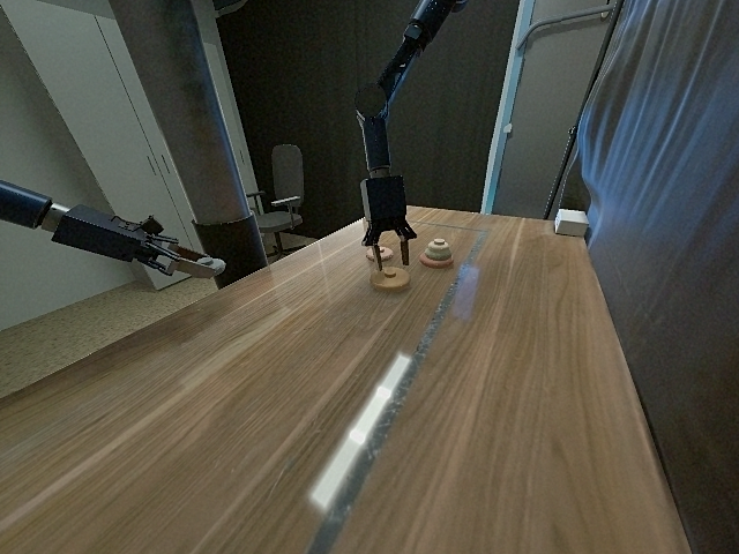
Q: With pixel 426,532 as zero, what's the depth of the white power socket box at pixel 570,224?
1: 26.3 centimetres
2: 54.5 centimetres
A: 2
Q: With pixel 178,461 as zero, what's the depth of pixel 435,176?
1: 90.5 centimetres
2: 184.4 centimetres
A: 2
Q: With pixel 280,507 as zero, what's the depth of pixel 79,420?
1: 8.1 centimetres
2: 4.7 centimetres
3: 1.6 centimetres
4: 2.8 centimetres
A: 1
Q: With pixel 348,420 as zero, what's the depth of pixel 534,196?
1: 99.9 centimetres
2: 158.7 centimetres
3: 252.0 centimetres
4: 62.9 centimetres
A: 2
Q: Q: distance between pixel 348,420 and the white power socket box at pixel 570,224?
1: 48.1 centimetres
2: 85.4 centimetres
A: 2
